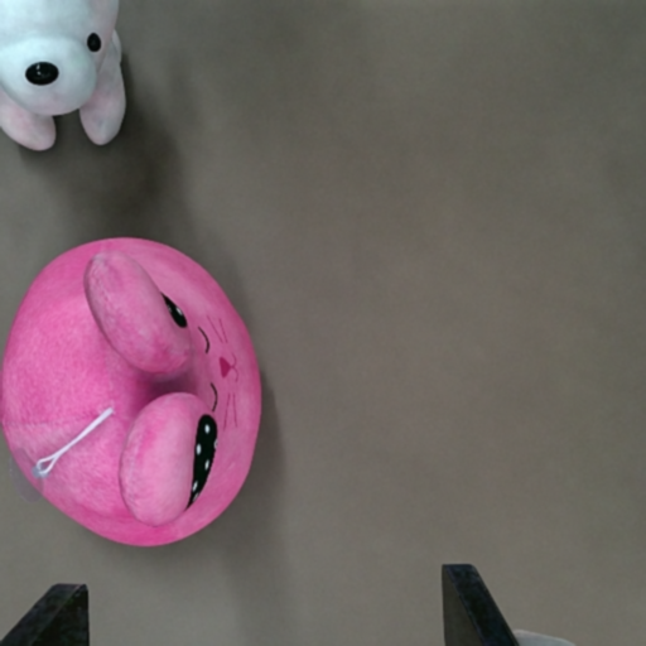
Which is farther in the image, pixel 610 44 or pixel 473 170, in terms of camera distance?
pixel 610 44

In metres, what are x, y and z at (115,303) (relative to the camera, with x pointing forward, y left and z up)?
(0.244, 0.087, 0.008)

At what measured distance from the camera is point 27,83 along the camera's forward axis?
32.3 cm

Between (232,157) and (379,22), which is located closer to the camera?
(232,157)

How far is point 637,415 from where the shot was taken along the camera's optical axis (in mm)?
503

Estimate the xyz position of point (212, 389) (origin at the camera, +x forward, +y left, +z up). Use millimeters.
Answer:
(324, 61, -37)

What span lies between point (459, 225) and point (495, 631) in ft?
1.41

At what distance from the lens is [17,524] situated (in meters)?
0.41

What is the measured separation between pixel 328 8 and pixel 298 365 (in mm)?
314

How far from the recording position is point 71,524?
41.7 cm

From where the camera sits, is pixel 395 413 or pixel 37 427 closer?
pixel 37 427

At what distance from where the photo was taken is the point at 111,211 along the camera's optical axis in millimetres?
455

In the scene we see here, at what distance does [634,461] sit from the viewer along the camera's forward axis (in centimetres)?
49.6

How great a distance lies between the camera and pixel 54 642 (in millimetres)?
118

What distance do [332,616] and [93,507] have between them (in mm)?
216

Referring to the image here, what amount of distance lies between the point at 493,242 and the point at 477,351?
96 millimetres

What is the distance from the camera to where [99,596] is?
16.26 inches
